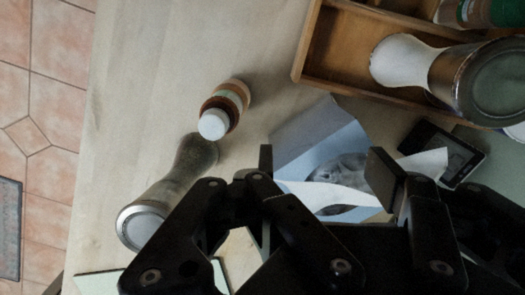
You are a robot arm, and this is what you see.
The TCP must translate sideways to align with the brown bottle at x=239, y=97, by 2.5 inches left.
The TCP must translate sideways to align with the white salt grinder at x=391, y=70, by 4.6 inches right.
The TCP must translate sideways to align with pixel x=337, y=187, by 1.0 inches right.
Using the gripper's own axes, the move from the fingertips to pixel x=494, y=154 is 10.1 inches right, 2.9 inches down and 6.3 inches forward.
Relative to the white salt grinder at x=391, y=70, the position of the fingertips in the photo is lower.
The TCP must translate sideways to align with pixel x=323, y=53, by 1.8 inches right.
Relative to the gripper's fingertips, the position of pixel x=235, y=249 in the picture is lower.
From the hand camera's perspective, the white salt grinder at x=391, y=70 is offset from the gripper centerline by 1.1 inches up.
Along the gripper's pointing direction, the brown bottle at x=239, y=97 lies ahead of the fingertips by 7.0 inches.
